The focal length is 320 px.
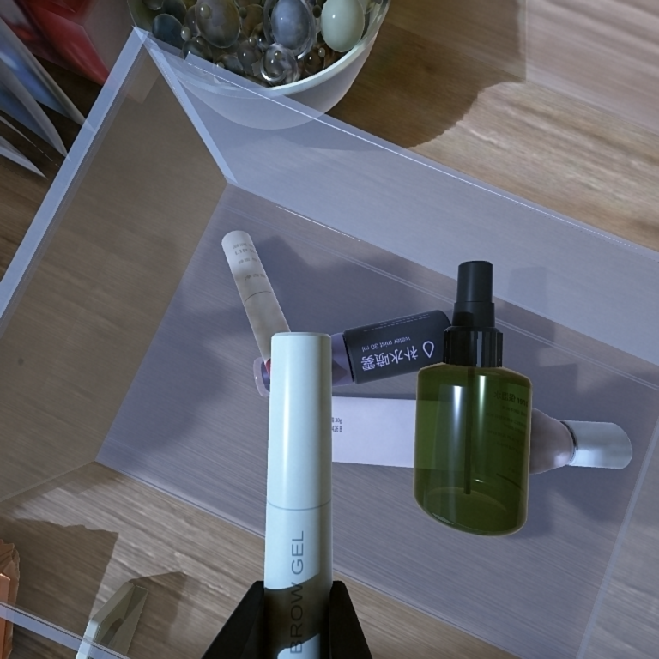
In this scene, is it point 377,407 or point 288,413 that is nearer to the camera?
point 288,413

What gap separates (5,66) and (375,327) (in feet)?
0.626

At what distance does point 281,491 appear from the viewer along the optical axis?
69 millimetres

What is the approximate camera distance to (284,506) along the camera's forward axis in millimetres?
68

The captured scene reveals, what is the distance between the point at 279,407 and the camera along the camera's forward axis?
0.071 meters

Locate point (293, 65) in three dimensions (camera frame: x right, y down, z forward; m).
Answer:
(-0.014, -0.106, 0.130)

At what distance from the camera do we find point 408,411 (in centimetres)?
15.8

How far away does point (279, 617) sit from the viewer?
0.216ft

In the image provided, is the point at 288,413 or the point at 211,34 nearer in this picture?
the point at 288,413

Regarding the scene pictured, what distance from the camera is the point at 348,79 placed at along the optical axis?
0.140 m

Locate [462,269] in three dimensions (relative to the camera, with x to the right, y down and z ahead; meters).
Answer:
(0.053, -0.024, 0.129)

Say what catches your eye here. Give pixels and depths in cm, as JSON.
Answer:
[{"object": "small tube", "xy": [244, 263], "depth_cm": 15.1}, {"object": "white bowl", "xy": [319, 92], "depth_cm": 13.4}, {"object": "pale green tube", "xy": [296, 415], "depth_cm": 7.0}, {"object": "green spray bottle", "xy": [477, 456], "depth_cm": 11.1}]

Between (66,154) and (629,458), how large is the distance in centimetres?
31.4

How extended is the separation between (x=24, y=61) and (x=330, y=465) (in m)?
0.219

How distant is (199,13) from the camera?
4.78 inches

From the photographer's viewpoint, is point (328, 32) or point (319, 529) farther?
point (328, 32)

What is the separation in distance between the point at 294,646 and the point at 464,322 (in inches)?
4.25

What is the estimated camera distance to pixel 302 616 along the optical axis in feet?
0.215
